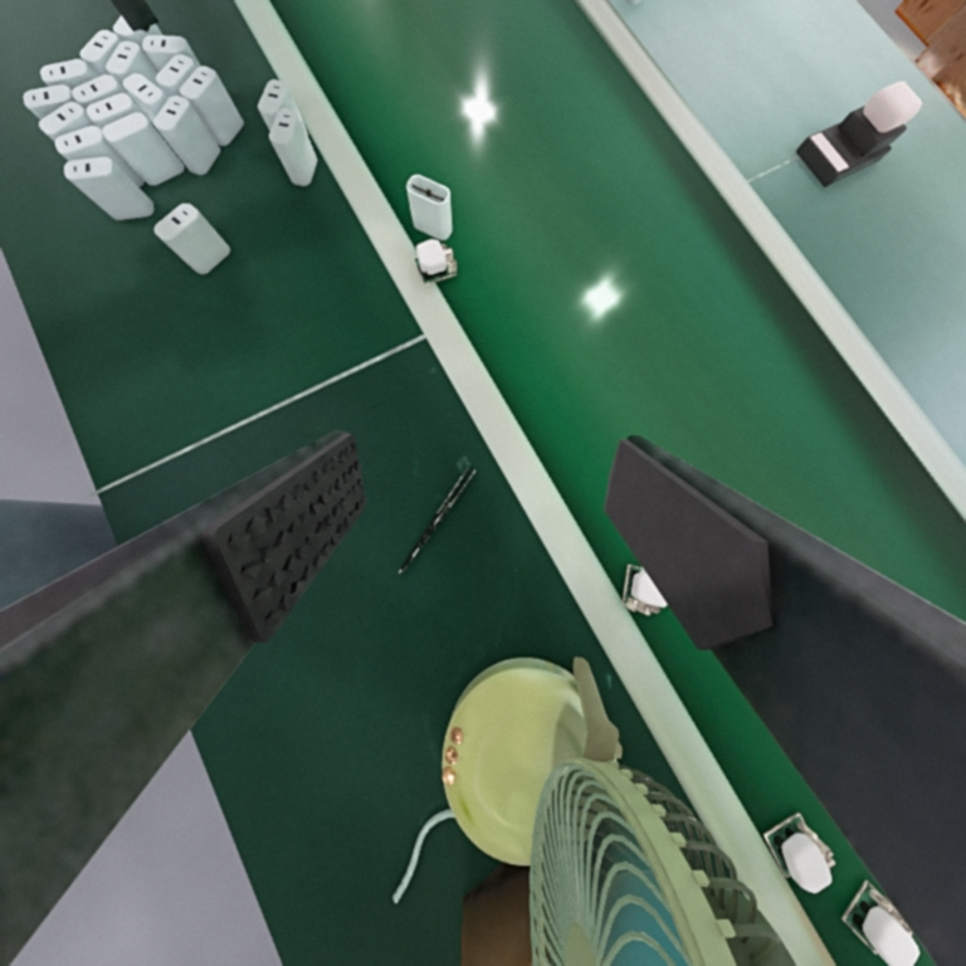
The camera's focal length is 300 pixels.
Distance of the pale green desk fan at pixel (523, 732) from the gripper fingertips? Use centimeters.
26.5 cm.
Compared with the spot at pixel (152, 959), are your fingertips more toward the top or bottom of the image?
Top.
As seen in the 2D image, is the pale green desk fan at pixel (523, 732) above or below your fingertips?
Below.
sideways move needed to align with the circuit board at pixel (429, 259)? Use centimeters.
Left: 6.5 cm.
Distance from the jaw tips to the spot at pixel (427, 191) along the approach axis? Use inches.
13.6 in.
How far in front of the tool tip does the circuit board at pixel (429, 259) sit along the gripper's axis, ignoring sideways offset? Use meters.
0.320 m.
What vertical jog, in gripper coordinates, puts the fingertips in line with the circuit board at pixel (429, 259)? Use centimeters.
Up: 11.6 cm.
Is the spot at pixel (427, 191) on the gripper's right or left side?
Left.
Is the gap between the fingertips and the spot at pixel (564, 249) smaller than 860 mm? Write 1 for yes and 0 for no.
1
